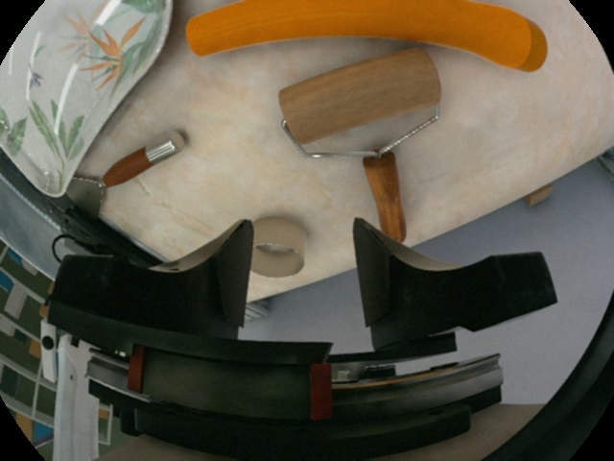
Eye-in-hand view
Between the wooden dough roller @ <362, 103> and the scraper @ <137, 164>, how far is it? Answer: As the crow flies, the scraper @ <137, 164> to the wooden dough roller @ <362, 103> is 18.7 centimeters.
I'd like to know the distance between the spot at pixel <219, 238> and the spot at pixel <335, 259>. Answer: In the real scene, the spot at pixel <219, 238> and the spot at pixel <335, 259> are separated by 22.2 centimeters, point to point.
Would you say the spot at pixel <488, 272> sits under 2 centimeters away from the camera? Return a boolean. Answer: false
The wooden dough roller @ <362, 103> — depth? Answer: Relative to the camera, the wooden dough roller @ <362, 103> sits at a depth of 12.0 centimeters.
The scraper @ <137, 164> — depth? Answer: The scraper @ <137, 164> lies at roughly 16.9 centimeters from the camera.
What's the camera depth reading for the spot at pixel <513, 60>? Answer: The spot at pixel <513, 60> has a depth from the camera of 8.2 centimeters.
